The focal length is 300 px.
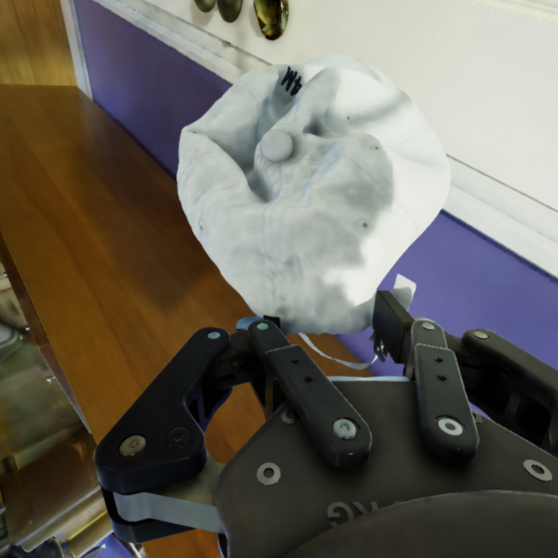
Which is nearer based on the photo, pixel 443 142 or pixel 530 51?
pixel 530 51

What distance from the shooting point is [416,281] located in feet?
1.394

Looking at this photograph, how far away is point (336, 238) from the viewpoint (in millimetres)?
123

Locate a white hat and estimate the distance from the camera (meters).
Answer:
(335, 168), 0.130 meters

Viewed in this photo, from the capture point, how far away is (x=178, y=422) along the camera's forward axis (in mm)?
77

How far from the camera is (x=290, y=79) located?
0.215m

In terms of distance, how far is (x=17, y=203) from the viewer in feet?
2.130

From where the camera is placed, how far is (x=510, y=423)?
10.3 cm

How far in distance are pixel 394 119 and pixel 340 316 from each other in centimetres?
14.2

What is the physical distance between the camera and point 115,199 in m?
0.724

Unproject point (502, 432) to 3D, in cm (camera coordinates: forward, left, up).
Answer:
(7.8, -5.8, -4.0)

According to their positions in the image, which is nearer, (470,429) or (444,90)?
(470,429)

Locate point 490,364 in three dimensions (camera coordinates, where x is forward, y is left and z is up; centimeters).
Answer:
(11.6, -8.2, -3.3)

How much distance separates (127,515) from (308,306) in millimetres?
87

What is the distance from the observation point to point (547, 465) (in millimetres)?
69

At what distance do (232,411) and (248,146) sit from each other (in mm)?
374

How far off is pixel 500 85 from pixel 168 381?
1.243ft

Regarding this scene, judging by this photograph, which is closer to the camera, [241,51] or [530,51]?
[530,51]
